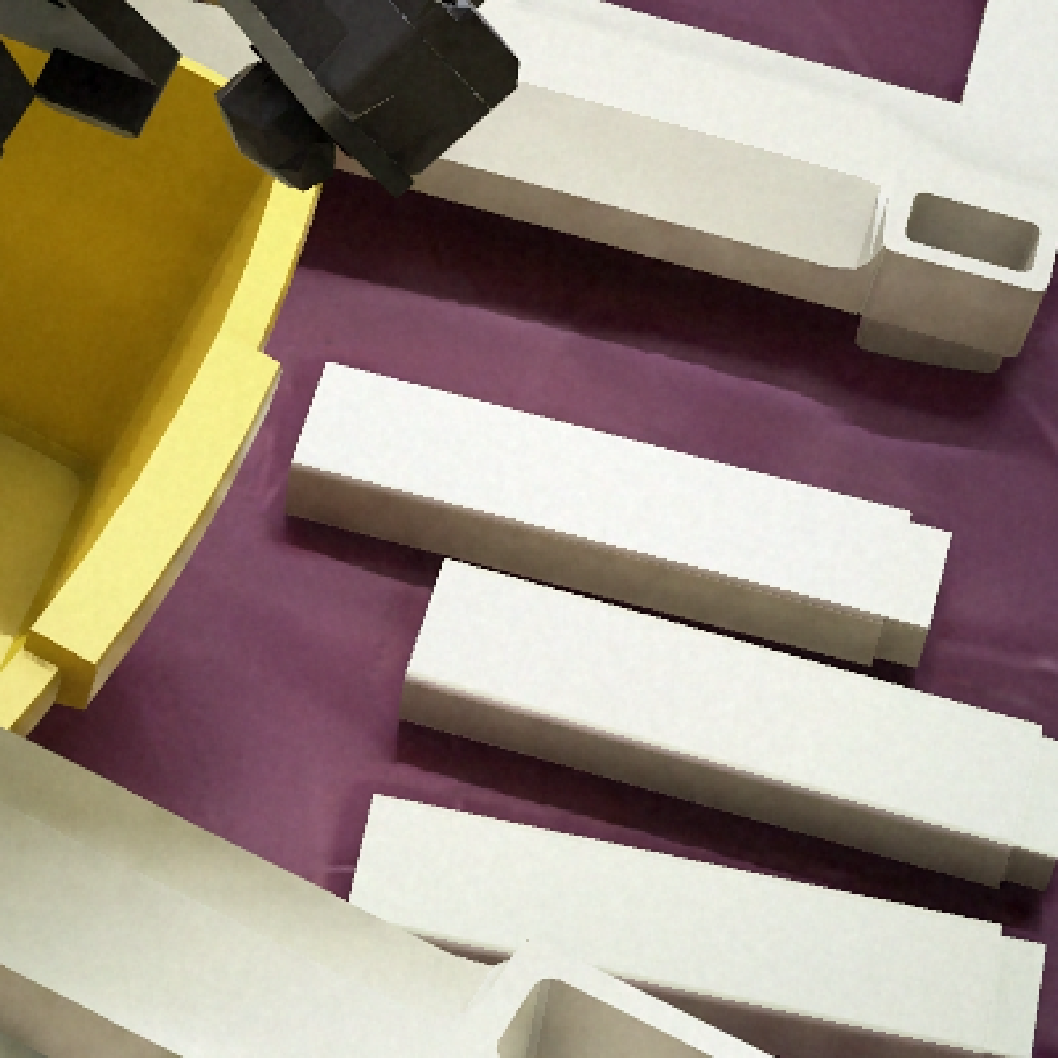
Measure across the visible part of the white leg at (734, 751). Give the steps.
Physical size ≈ 4.1 cm
Edges: (719, 809), (764, 648)
Size in pixels = √((764 - 719)² + (809 - 648)²) = 167 px
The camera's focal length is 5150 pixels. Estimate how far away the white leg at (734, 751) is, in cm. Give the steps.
Distance from the camera = focal length · physical size / size in pixels = 5150 · 4.1 / 167 = 126.4 cm
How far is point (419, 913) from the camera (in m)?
1.19
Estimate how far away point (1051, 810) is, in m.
1.23
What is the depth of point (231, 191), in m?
1.20
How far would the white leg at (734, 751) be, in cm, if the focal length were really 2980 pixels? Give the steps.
Distance from the camera = focal length · physical size / size in pixels = 2980 · 4.1 / 167 = 73.2 cm
